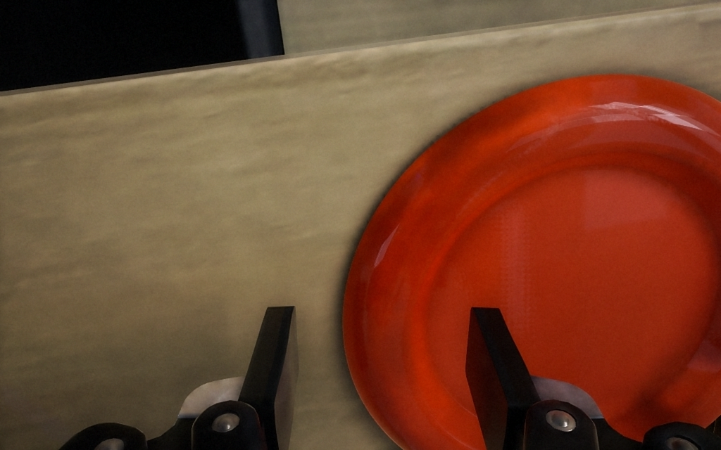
How much up-down offset separates the point at column 32, row 282 from the TCP's approach line in the tool frame? [meters] Roughly is fine.
0.01 metres up
What's the image-vertical offset of the point at column 67, row 395 from the gripper's line in the wrist camera? [meters] Roughly is fine.
0.03 metres down
Distance of the point at column 113, row 320 from the gripper fingertips? [meters] Roughly is fine.
0.08 metres
For alignment with the point at column 67, row 395, is a left correction of the hand required? Write 1 for yes and 0 for no.
1
How much more must the gripper move forward for its fingers to be level with the point at column 67, row 395? [meters] Roughly is fine.
0.01 metres
In the direction the gripper is pointing, how far off is the point at column 32, row 282? [meters] Roughly is fine.
0.01 metres
How far do the fingertips need to slide left or right to match up with the point at column 32, row 282? [meters] Roughly is fine.
0.10 metres left
